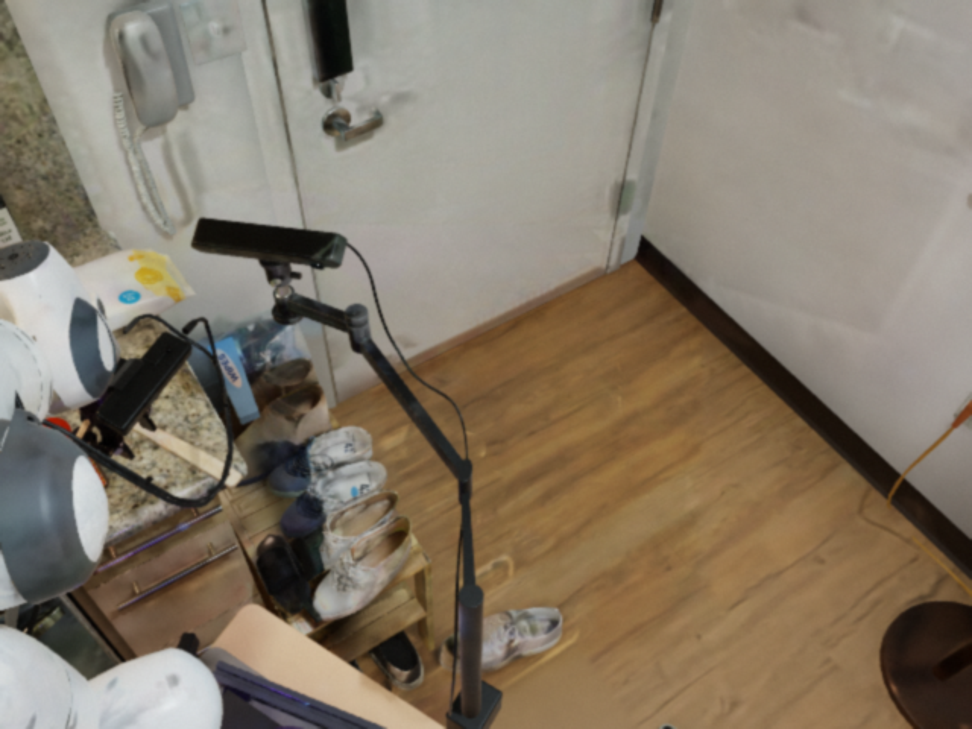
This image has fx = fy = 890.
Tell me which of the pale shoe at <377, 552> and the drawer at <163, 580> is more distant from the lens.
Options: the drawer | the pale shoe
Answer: the pale shoe
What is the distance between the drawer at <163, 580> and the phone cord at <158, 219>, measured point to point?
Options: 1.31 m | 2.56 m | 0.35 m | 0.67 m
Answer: 0.67 m
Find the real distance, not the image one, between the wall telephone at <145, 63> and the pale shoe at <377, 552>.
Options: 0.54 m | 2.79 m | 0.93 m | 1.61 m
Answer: 0.93 m
